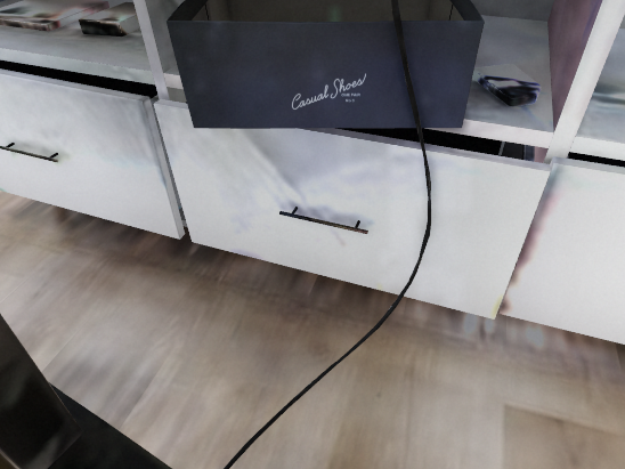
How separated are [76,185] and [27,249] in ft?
0.882

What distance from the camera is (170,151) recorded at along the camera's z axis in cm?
67.8

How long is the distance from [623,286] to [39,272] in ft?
3.308

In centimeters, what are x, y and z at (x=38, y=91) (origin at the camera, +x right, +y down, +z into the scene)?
(-41.6, -21.7, 70.2)

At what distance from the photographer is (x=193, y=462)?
62.7cm

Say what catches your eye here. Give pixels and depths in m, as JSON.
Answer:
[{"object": "flat case", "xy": [116, 17], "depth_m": 0.757}, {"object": "booklet", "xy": [61, 7], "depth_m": 0.845}]

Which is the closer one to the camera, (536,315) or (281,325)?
(536,315)

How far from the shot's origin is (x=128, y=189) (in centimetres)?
77.1

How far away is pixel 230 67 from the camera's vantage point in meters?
0.458

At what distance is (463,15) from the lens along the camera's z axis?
1.629 feet

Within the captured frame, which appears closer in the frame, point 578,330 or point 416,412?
point 578,330

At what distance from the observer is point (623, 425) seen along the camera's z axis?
2.114ft

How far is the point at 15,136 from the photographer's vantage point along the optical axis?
31.18 inches

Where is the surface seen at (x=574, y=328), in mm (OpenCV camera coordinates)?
(370, 132, 615)

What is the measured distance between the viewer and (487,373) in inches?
28.20

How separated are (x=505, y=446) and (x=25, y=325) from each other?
0.820 m

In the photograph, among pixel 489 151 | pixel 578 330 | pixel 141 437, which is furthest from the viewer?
pixel 489 151

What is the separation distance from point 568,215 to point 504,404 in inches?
12.87
